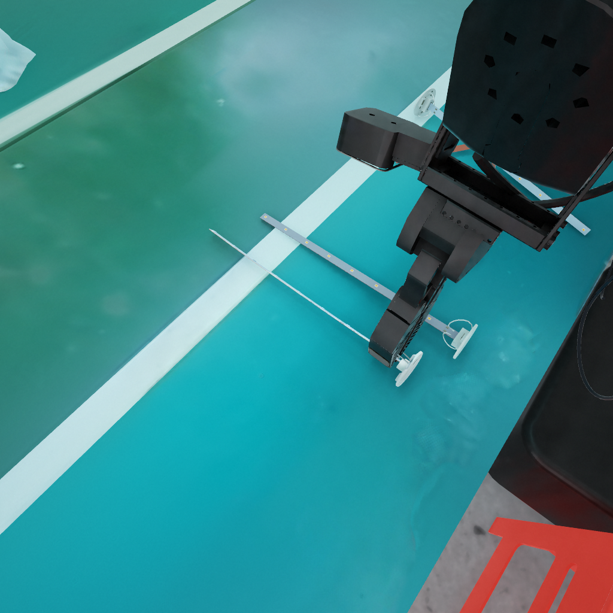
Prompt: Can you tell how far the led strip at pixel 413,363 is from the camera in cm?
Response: 41.8 cm

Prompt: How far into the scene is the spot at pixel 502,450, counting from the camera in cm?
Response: 91.6 cm

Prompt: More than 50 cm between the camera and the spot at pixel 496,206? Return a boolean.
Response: false

